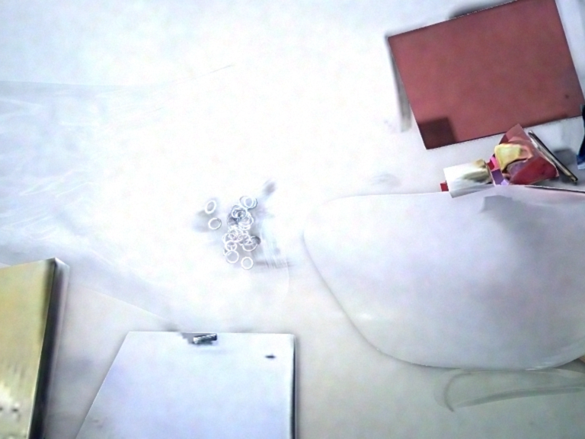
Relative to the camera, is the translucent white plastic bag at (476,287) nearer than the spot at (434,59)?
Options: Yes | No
Yes
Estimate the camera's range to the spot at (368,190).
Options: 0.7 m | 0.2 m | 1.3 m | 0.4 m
1.3 m
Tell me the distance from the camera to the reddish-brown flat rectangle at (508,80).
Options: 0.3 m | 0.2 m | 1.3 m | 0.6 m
1.3 m
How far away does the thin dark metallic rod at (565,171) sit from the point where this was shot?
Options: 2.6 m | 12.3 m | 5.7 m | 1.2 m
1.2 m
